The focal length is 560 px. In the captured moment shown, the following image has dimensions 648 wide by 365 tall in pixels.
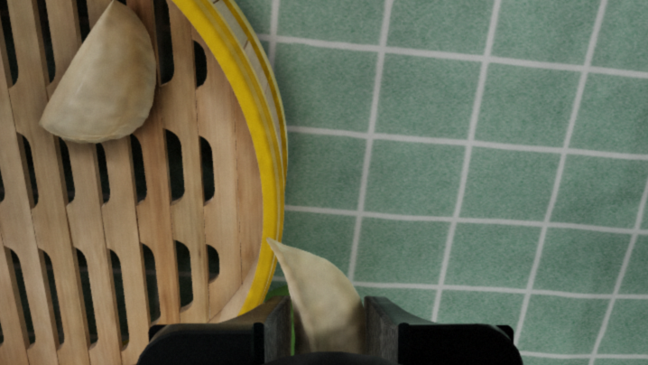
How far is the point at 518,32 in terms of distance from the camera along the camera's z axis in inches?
9.72

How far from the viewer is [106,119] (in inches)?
7.80

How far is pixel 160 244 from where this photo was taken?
0.24m

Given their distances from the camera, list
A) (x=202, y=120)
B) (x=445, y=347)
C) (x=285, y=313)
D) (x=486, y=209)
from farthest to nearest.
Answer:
(x=486, y=209), (x=202, y=120), (x=285, y=313), (x=445, y=347)

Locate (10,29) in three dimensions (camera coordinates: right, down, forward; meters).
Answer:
(-0.129, -0.063, 0.232)

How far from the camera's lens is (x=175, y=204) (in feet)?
0.77

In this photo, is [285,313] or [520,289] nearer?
[285,313]

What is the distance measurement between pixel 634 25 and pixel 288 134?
0.16 metres

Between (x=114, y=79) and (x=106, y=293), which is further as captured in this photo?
(x=106, y=293)

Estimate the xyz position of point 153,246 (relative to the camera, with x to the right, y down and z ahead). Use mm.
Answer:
(-73, 27, 242)

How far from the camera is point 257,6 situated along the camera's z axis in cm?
23.5

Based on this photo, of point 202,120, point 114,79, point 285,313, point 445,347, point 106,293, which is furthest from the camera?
point 106,293

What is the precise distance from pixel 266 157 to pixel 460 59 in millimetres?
110

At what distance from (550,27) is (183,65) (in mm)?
157

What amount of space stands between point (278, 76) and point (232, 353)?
6.34 inches

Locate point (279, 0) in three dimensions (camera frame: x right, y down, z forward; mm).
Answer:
(-19, -76, 235)

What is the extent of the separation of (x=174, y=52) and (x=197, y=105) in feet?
0.07

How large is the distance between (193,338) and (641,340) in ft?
0.96

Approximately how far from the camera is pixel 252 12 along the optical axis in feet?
0.78

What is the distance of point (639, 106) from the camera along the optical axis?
0.26 meters

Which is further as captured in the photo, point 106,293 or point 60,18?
point 106,293

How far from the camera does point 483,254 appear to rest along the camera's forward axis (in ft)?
0.94

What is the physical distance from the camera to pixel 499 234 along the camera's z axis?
283mm
